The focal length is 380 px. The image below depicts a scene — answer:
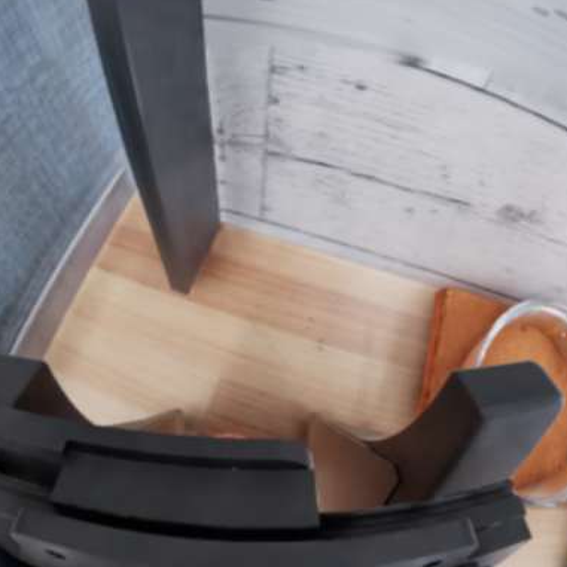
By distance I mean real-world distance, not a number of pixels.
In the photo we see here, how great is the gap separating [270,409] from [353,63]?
0.142 metres

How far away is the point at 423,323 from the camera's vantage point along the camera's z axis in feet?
0.619

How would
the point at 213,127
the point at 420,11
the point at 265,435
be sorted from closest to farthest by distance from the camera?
the point at 420,11, the point at 213,127, the point at 265,435

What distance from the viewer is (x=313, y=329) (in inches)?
7.20

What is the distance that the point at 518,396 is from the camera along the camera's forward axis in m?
0.049

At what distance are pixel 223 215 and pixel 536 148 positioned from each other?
15.1 centimetres

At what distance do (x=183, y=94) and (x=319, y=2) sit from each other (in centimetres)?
5.0

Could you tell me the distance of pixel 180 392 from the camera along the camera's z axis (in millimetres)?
164

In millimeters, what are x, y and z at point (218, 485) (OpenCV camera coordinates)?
(-6, 22, 37)

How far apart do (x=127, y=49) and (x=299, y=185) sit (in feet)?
0.339

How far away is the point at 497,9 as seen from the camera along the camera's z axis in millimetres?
68

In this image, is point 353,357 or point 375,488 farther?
point 353,357

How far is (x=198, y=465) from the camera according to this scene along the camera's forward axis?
3.9cm

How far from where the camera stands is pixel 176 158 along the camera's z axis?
113 millimetres

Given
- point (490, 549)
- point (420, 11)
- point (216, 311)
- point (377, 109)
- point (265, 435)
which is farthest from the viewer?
point (216, 311)

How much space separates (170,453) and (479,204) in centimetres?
14.0

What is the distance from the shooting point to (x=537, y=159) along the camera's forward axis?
105 mm

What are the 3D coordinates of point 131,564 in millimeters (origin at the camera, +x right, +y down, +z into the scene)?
(-13, 27, 27)

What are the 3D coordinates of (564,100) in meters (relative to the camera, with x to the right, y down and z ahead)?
(0.087, -0.051, 0.083)

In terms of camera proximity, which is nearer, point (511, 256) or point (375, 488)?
point (375, 488)

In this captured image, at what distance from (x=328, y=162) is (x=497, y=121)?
0.218 ft

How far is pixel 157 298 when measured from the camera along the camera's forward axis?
182mm
